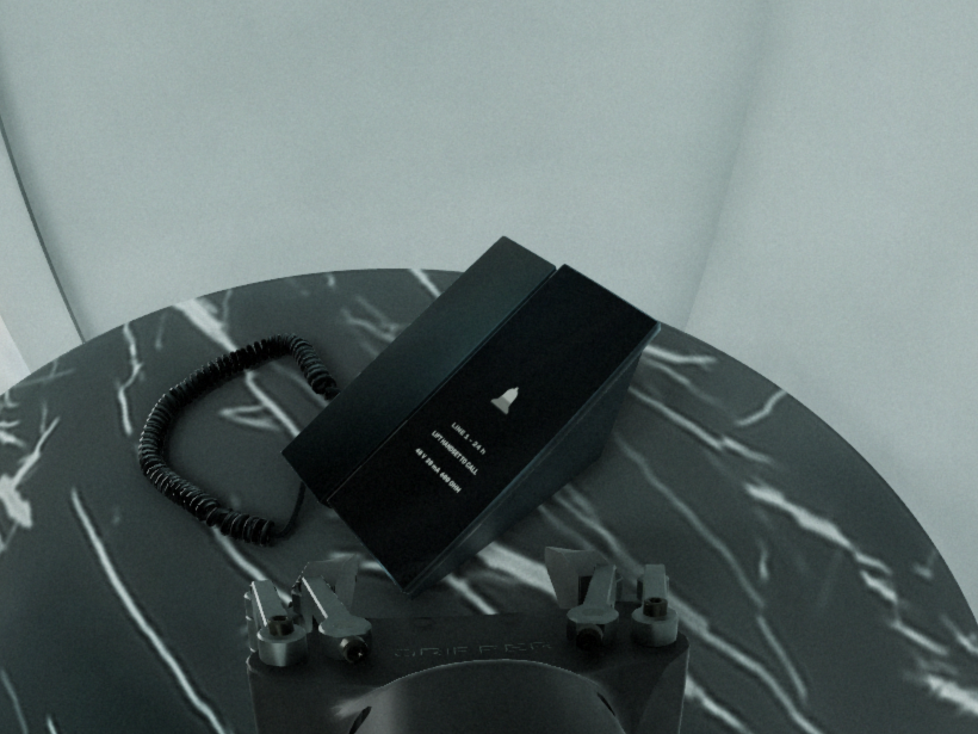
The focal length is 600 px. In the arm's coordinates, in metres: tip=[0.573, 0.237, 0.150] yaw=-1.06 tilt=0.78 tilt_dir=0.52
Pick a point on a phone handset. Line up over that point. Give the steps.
Phone handset: at (378, 402)
Where the gripper would land: (447, 633)
Offset right in the image ≈ -0.034 m
Offset up in the image ≈ 0.117 m
Image right, in the arm's axes = (cos(yaw), sin(yaw)) = (cos(-1.06), sin(-1.06)) = (0.489, -0.872)
Image up, in the arm's axes = (-sin(yaw), cos(yaw)) = (0.872, 0.489)
Move = offset right × image right + offset up × image up = -0.034 × (0.489, -0.872) + 0.117 × (0.872, 0.489) = (0.085, 0.087) m
New position = tip + move = (0.573, 0.237) + (0.085, 0.087) = (0.658, 0.324) m
Distance to move = √(0.085² + 0.087²) = 0.122 m
Lined up to begin with (within 0.02 m)? 0.122 ≥ 0.02, so no
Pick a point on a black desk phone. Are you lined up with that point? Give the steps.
Black desk phone: at (557, 409)
Where the gripper would land: (447, 633)
Offset right in the image ≈ 0.059 m
Offset up in the image ≈ 0.086 m
Image right, in the arm's axes = (cos(yaw), sin(yaw)) = (cos(-1.06), sin(-1.06)) = (0.489, -0.872)
Image up, in the arm's axes = (-sin(yaw), cos(yaw)) = (0.872, 0.489)
Move = offset right × image right + offset up × image up = 0.059 × (0.489, -0.872) + 0.086 × (0.872, 0.489) = (0.104, -0.009) m
New position = tip + move = (0.573, 0.237) + (0.104, -0.009) = (0.677, 0.228) m
Distance to move = √(0.104² + (-0.009)²) = 0.104 m
Lined up (within 0.02 m)? 0.104 ≥ 0.02, so no
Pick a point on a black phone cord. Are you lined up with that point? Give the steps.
Black phone cord: at (179, 398)
Where the gripper would land: (447, 633)
Offset right in the image ≈ -0.180 m
Offset up in the image ≈ 0.161 m
Image right, in the arm's axes = (cos(yaw), sin(yaw)) = (cos(-1.06), sin(-1.06)) = (0.489, -0.872)
Image up, in the arm's axes = (-sin(yaw), cos(yaw)) = (0.872, 0.489)
Move = offset right × image right + offset up × image up = -0.180 × (0.489, -0.872) + 0.161 × (0.872, 0.489) = (0.052, 0.236) m
New position = tip + move = (0.573, 0.237) + (0.052, 0.236) = (0.625, 0.473) m
Distance to move = √(0.052² + 0.236²) = 0.242 m
Lined up (within 0.02 m)? 0.242 ≥ 0.02, so no
